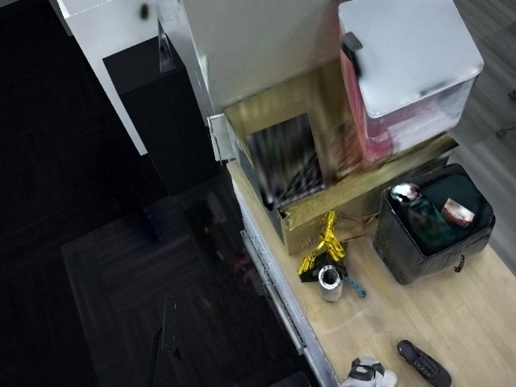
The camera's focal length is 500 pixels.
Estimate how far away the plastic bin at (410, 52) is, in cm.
184.4
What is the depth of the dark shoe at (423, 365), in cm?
181.0
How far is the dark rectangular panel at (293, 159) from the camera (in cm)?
199.2
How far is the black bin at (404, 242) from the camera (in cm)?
192.8
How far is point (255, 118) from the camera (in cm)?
214.7
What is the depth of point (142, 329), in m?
2.96
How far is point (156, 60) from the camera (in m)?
2.68
